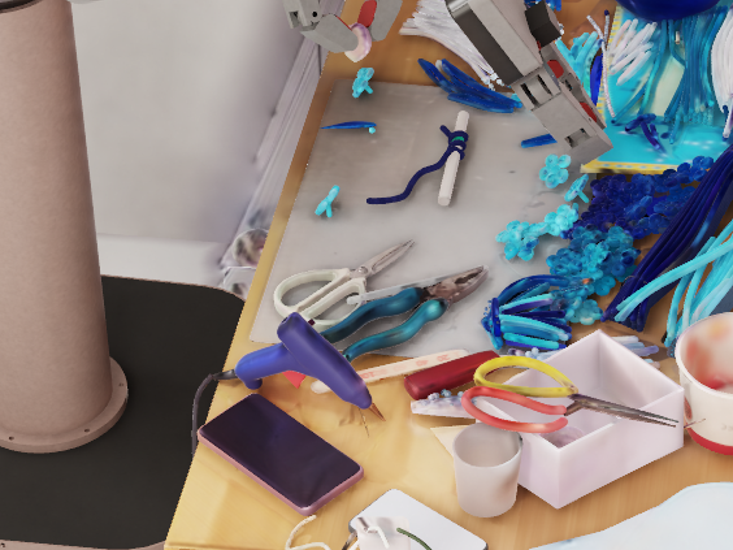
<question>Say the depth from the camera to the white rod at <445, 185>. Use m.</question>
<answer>roughly 2.85 m</answer>
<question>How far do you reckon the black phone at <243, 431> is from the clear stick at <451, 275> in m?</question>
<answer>roughly 0.30 m</answer>
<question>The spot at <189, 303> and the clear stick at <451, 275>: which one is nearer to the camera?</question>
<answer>the clear stick at <451, 275></answer>
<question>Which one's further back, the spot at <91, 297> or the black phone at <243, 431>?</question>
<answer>the spot at <91, 297></answer>
